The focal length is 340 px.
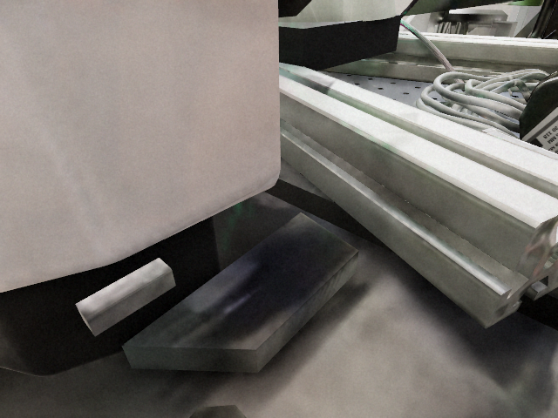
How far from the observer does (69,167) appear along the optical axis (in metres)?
0.065

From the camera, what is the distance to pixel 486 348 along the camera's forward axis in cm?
11.4

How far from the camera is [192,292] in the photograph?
0.399 feet

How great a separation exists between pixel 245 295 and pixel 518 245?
81 mm

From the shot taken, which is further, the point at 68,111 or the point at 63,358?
the point at 63,358

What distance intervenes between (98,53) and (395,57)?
0.355 m

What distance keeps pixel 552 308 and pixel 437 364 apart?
0.151ft

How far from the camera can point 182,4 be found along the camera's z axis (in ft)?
0.223

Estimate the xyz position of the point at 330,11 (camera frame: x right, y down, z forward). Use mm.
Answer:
(37, -139, 242)

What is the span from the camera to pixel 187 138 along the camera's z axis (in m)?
0.081

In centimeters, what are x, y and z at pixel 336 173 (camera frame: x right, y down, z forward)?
(2.6, -1.6, 15.4)

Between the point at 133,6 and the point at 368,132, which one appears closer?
the point at 133,6

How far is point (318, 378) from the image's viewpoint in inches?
4.17

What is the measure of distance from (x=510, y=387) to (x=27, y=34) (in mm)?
144

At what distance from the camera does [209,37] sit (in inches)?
2.95

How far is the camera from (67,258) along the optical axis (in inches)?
2.95

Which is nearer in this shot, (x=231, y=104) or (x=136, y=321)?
(x=231, y=104)

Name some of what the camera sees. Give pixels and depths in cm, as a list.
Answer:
- dark gray slab (225,327): 10.7 cm
